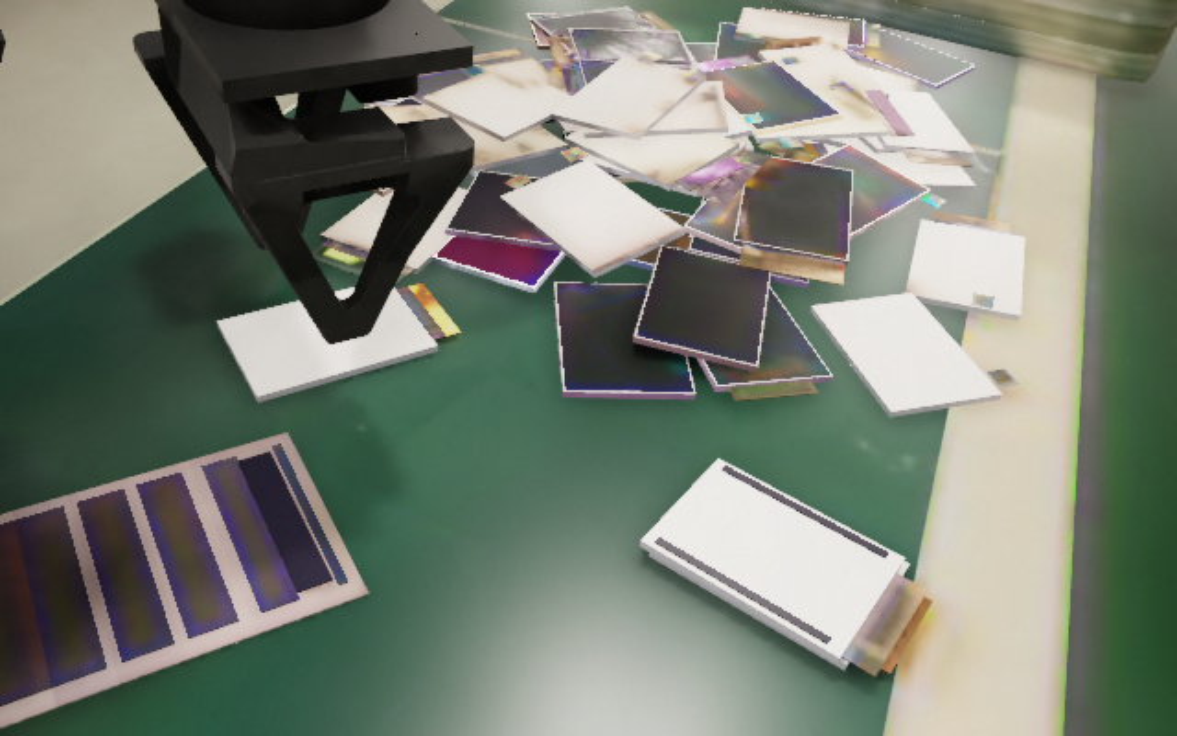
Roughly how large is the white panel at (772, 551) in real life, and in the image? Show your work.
Physical size ≈ 7.3 cm
Opposite edges: (680, 497), (904, 630)
Size in the image = √((904 - 680)² + (630 - 497)²) = 261 px
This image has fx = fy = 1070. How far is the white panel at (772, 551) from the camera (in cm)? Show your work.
Distance = focal length × physical size / size in the image = 1070 × 7.3 / 261 = 29.9 cm
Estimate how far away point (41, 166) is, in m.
1.840
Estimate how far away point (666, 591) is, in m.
0.301
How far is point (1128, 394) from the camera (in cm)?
39.8
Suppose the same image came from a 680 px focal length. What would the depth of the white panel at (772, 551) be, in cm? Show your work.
Distance = focal length × physical size / size in the image = 680 × 7.3 / 261 = 19.0 cm
